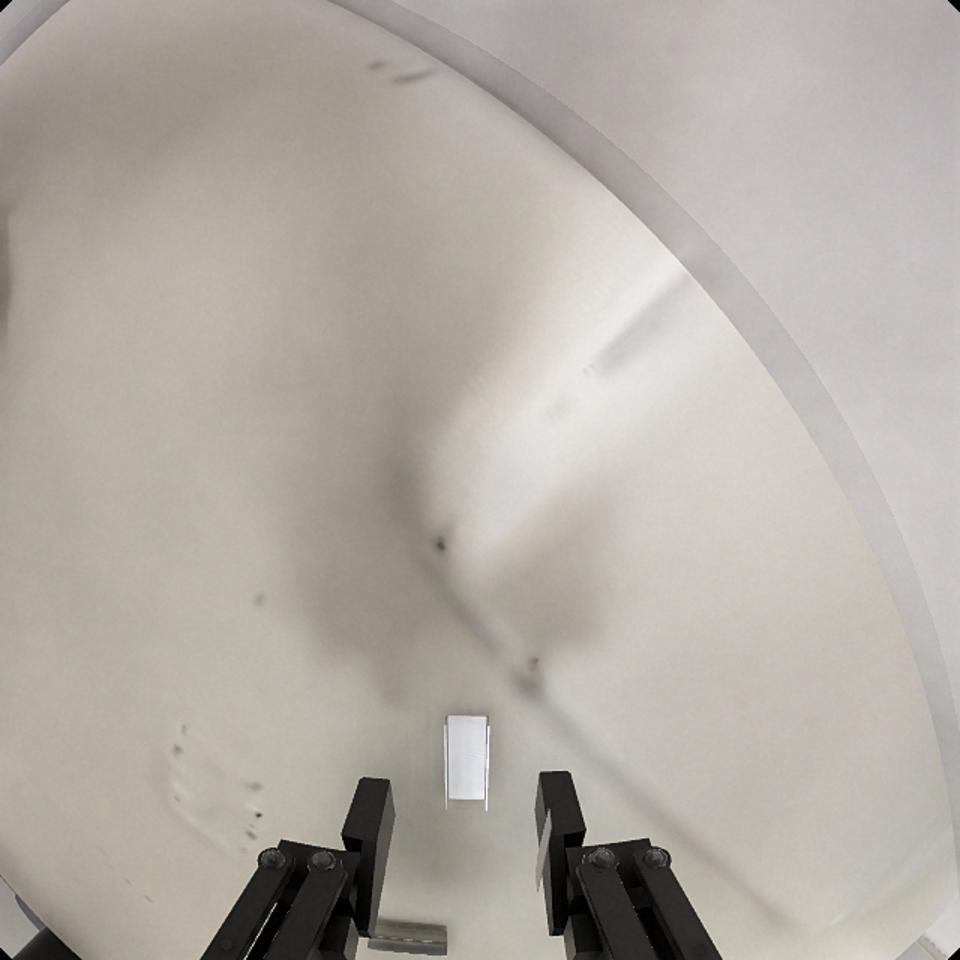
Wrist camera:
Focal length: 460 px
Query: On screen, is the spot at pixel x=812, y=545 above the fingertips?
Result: yep
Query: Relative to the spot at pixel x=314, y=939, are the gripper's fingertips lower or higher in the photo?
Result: higher
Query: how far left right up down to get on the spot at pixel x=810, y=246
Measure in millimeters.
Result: 80 millimetres right, 131 millimetres up
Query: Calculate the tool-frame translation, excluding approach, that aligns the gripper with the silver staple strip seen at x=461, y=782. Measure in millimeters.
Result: 2 millimetres left, 21 millimetres down
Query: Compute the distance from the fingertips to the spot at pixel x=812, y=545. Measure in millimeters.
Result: 130 millimetres
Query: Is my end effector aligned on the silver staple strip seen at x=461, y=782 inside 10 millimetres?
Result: nope
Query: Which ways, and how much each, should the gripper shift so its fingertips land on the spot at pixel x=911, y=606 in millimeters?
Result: 164 millimetres right, 26 millimetres up, 27 millimetres forward
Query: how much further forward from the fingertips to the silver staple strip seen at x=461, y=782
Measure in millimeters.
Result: 26 millimetres
